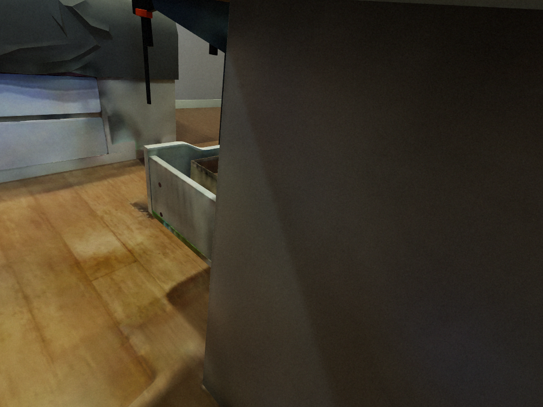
(1) What is the distance between point <185, 181> and point <383, 187>, measured point to point in inches?
Solution: ~12.6 inches
(2) What is the distance between point <476, 97> and point <380, 220>, measured point to point in inches?
Solution: ~3.9 inches
(3) What is the distance between point <408, 270> and point <81, 94>, measured point to point in inches?
Solution: ~58.9 inches
(4) Checking: how far is point <383, 187> from my camera right now in inches?
Solution: ~7.9 inches
(5) How far away does point <185, 181> sit from the point where this was shot in inches?
Solution: ~16.8 inches
